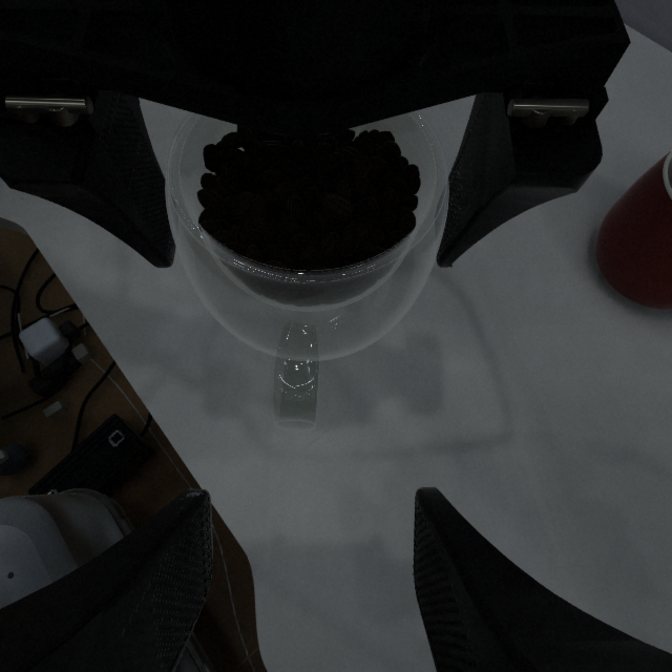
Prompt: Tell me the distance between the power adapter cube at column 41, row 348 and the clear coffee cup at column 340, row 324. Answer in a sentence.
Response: I get 1116 mm.

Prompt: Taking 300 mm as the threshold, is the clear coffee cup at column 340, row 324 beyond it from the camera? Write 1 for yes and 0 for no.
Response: 0

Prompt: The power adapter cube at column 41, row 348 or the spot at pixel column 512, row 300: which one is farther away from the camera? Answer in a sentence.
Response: The power adapter cube at column 41, row 348 is more distant.

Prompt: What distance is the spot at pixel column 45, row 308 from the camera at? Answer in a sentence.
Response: The depth is 1203 mm.

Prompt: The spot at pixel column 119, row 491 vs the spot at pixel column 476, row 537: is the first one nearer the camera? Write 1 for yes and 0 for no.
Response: 0

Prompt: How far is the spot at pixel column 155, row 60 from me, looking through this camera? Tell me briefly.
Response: 106 mm or so.

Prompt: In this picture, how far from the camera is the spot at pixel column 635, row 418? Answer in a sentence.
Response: That's 326 mm.

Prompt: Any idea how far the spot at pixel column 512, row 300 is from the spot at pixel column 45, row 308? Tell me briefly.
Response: About 1197 mm, straight-line.

